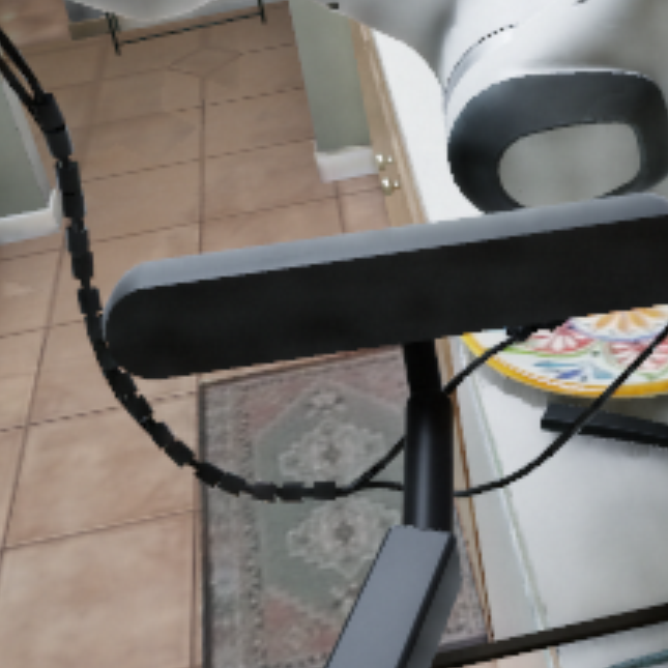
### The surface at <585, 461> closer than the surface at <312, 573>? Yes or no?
Yes.

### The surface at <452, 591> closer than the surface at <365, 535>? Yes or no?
Yes.

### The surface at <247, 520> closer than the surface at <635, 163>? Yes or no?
No.

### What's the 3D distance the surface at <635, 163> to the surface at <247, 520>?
67 inches.

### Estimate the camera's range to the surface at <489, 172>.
23 inches.

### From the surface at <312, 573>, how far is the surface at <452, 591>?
70 inches.

